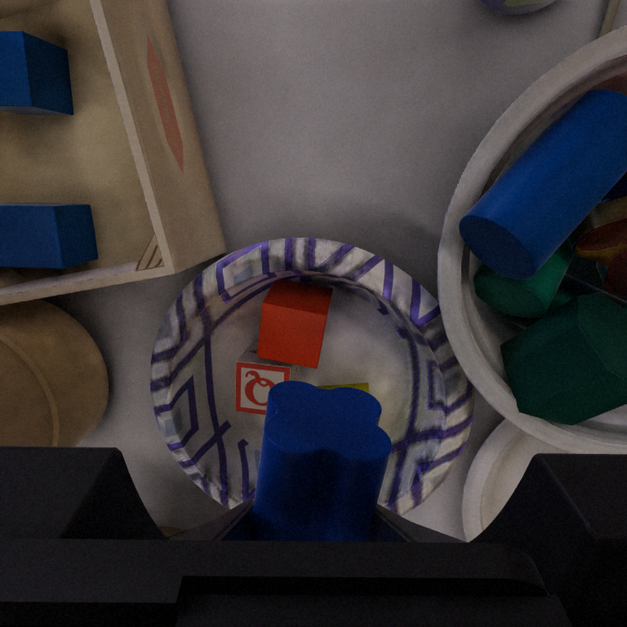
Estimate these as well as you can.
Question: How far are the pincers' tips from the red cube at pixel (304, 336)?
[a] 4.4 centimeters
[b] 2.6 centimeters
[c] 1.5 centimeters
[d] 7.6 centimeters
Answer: [d]

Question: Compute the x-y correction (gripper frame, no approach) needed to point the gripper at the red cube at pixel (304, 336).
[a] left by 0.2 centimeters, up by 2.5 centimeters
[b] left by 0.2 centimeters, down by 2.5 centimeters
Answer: [a]

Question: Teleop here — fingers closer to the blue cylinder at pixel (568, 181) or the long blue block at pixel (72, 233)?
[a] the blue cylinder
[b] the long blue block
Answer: [a]

